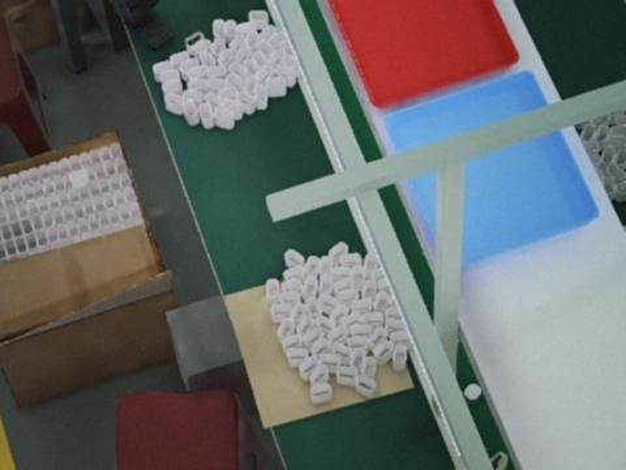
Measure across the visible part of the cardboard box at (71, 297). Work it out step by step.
Real size ≈ 62.5 cm
Edges: (27, 157), (98, 382)
Size in the image = sqrt((98 - 27)^2 + (382 - 157)^2) = 236 px
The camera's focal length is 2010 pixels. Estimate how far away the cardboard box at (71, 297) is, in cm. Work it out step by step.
Distance = focal length * real size / size in the image = 2010 * 62.5 / 236 = 532.3 cm
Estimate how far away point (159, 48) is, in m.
4.99
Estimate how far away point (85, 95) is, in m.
5.84
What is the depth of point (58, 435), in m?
5.34
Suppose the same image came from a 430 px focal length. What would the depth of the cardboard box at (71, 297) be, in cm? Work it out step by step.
Distance = focal length * real size / size in the image = 430 * 62.5 / 236 = 113.9 cm
